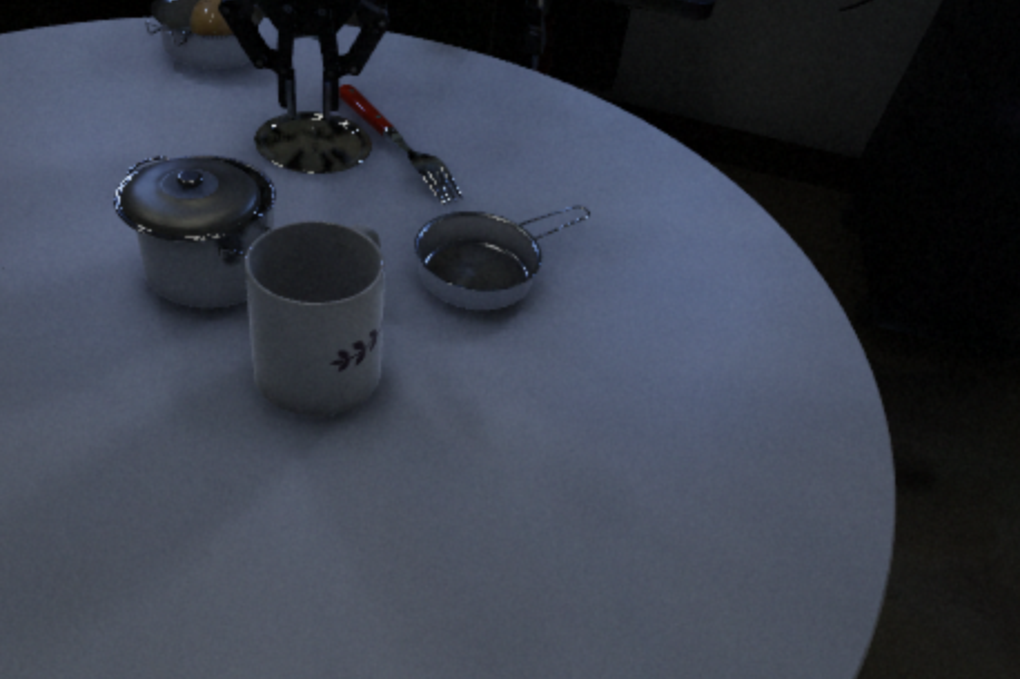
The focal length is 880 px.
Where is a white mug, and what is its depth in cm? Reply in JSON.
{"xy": [295, 366], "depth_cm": 53.7}
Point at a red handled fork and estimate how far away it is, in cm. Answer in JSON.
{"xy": [386, 132], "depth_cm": 80.7}
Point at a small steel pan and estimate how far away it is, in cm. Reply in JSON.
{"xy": [475, 248], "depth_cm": 72.5}
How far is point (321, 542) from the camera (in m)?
0.506
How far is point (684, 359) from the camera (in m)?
0.676
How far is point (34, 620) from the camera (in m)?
0.444
